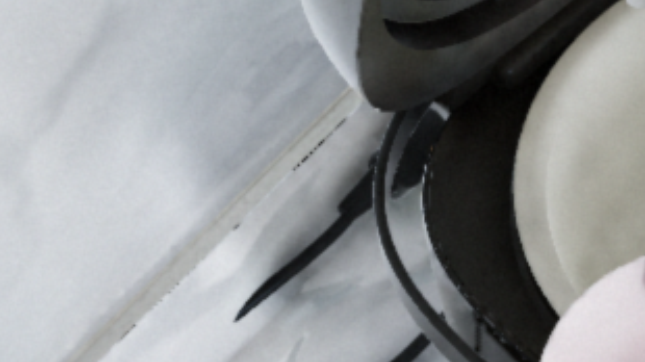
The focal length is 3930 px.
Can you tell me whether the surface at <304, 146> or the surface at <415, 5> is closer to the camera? surface at <415, 5>
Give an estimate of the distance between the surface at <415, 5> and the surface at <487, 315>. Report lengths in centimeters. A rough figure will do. 11
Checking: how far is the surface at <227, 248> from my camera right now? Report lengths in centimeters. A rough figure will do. 155
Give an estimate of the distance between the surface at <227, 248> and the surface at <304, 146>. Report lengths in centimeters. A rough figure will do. 6
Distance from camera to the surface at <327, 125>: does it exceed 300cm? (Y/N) N
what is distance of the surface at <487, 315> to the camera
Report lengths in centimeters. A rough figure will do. 137
